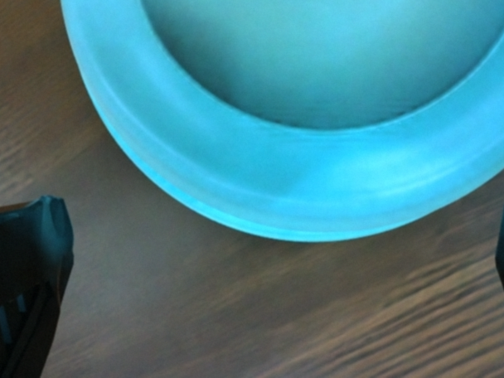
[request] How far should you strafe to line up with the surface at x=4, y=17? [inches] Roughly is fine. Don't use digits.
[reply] left five inches
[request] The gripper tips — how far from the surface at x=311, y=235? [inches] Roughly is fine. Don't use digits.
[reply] three inches
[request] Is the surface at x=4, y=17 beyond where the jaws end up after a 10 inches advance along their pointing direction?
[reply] no
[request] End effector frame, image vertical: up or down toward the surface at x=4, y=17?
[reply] up
